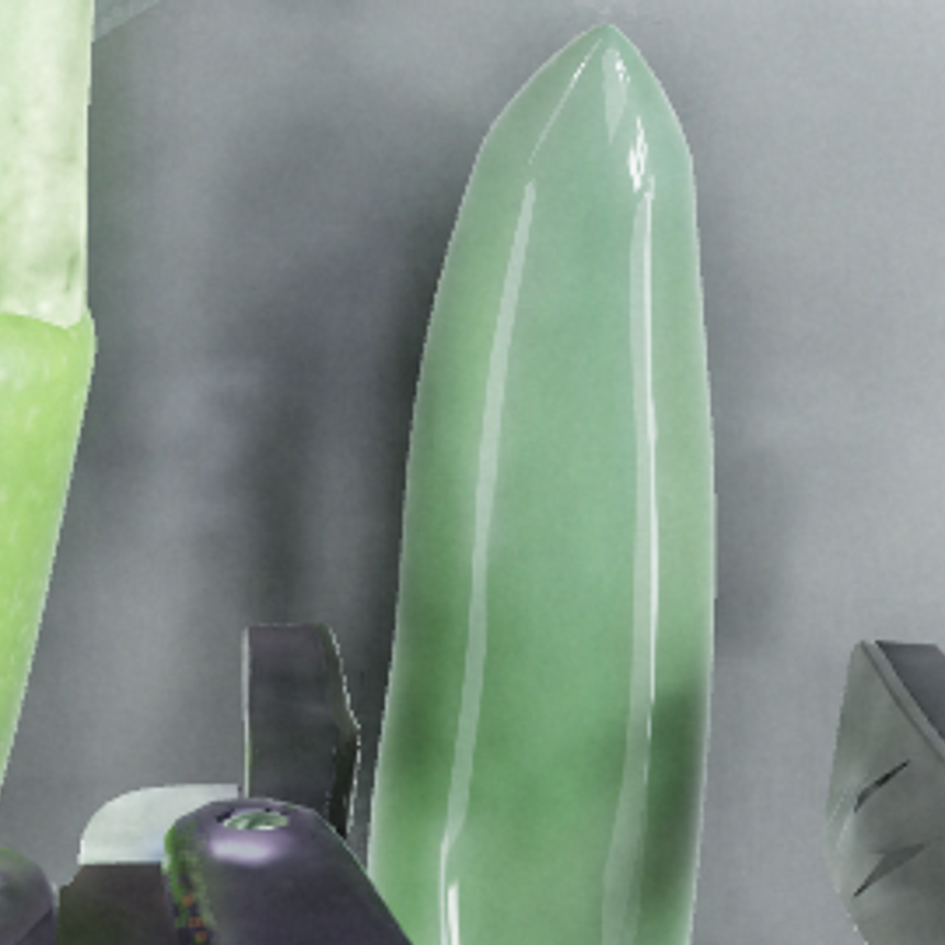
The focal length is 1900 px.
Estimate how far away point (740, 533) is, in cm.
18.4
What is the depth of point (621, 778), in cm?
16.6
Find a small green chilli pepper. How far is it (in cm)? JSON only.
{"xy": [547, 435], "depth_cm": 15.5}
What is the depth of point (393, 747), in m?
0.17
